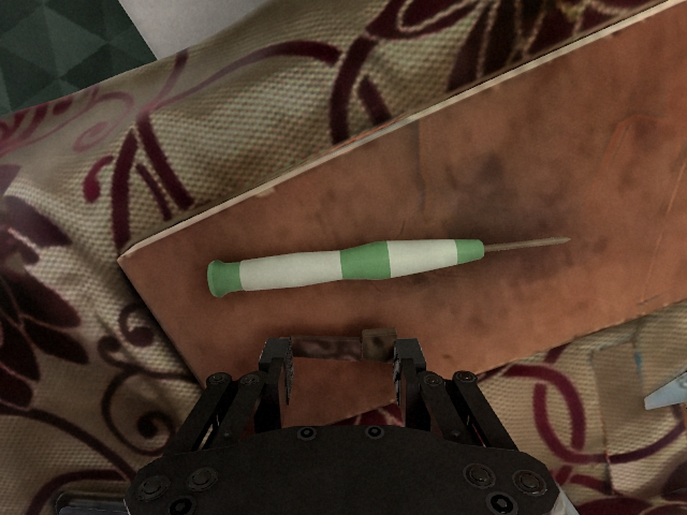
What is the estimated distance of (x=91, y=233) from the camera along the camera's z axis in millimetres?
187

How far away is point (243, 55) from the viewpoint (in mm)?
194

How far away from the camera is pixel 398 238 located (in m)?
0.173

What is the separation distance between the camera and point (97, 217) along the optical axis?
0.609 ft

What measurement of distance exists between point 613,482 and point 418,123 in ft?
0.754

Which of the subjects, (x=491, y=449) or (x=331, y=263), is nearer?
(x=491, y=449)

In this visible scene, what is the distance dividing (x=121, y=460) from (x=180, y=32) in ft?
1.503

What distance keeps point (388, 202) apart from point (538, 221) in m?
0.058

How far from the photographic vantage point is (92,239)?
187 millimetres

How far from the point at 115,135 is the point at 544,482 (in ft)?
0.651

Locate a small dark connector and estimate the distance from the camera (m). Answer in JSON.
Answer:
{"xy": [303, 349], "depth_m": 0.163}

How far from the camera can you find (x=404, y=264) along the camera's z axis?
164mm

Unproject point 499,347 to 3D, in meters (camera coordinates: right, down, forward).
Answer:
(0.067, 0.039, 0.192)

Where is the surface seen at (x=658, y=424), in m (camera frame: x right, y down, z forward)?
(0.162, 0.086, 0.229)

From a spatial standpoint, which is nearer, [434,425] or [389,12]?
[434,425]

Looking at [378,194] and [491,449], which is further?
[378,194]

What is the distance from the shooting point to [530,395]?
0.224 meters

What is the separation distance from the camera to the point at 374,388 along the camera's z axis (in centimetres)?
20.0
